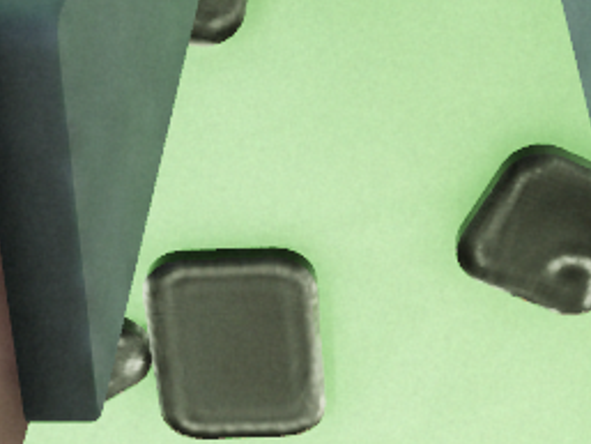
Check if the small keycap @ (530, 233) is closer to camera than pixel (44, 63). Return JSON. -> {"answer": false}
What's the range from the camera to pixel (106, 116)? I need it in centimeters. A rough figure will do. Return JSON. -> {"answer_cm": 6}
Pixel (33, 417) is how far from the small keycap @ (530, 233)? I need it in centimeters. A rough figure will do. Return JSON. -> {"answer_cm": 8}
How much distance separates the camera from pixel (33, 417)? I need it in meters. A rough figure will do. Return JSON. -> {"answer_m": 0.06}
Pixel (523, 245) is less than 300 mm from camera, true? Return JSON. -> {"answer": true}
